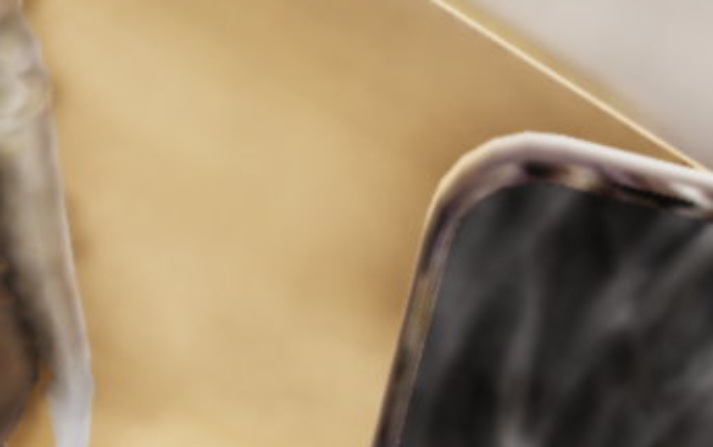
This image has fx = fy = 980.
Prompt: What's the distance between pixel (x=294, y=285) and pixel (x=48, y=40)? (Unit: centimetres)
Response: The distance is about 5.0 cm.

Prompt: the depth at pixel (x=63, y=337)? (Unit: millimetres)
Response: 167 mm, roughly.

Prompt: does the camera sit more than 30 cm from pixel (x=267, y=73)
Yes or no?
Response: No

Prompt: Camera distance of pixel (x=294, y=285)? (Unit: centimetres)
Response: The depth is 15.7 cm.

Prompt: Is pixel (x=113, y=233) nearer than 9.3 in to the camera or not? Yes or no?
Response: Yes

